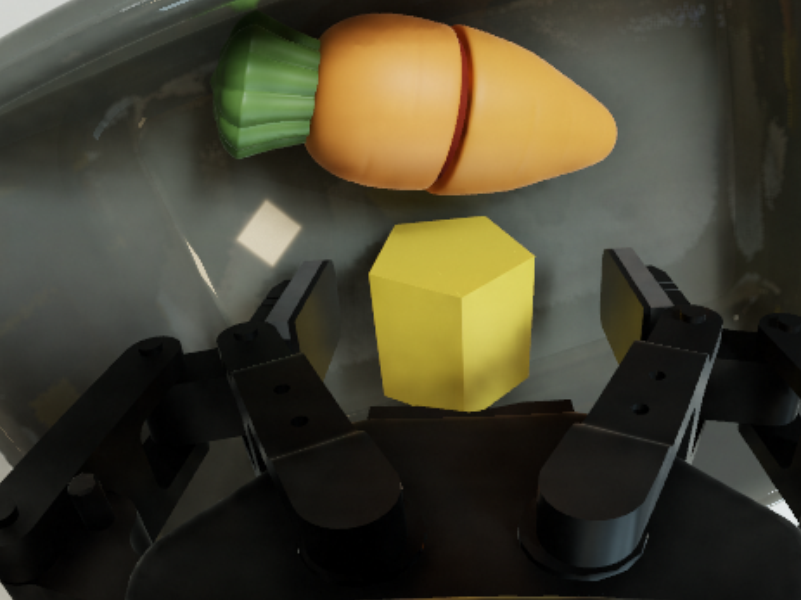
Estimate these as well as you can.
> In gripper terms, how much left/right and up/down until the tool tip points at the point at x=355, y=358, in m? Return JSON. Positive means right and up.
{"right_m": -0.034, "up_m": -0.032}
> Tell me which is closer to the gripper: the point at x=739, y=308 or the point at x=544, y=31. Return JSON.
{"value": "point at x=544, y=31"}
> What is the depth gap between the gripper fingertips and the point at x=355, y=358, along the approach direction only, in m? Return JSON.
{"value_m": 0.018}
